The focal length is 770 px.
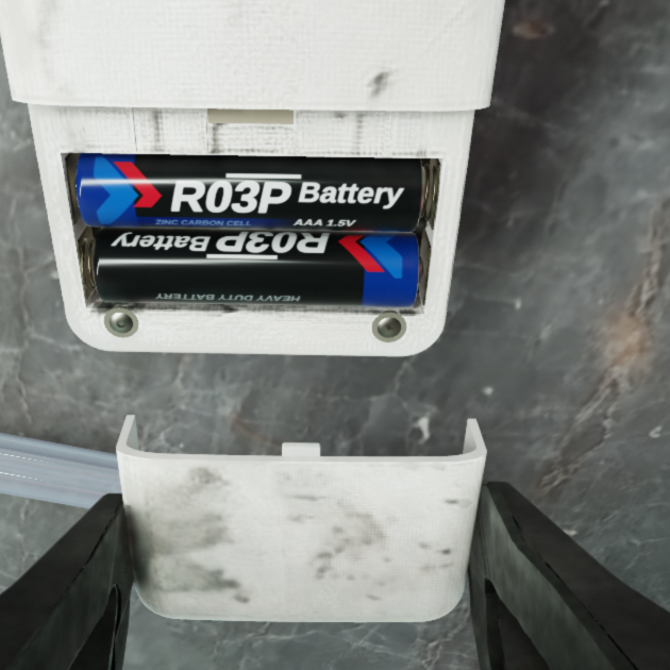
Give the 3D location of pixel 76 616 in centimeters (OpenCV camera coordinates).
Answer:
(-3.1, 3.4, 9.1)

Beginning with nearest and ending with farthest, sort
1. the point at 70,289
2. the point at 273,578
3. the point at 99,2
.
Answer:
the point at 99,2, the point at 70,289, the point at 273,578

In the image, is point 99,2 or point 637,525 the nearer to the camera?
point 99,2

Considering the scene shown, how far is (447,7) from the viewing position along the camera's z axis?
0.082 metres

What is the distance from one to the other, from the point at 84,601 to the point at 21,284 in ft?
0.357

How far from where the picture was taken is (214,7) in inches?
3.17

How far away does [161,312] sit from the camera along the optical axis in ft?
0.341

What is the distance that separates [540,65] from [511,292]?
0.053 m

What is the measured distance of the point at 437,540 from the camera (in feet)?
0.394

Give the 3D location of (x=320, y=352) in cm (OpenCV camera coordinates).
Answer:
(-0.2, 0.2, 10.8)

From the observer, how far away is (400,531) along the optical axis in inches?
4.68

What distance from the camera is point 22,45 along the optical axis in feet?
0.270

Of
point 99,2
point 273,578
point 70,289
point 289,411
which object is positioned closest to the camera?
point 99,2

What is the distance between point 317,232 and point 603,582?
0.055 m

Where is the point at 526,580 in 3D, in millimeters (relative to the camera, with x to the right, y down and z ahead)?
(24, 30, 97)

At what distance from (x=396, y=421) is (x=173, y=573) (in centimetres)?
9.7

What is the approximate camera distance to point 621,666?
0.074 metres

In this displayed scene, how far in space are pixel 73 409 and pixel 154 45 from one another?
140 mm

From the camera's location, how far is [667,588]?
246mm

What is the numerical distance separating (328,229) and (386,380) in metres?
0.107

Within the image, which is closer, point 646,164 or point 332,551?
point 332,551

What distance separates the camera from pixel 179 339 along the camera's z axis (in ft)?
0.349

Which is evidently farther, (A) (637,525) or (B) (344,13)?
(A) (637,525)
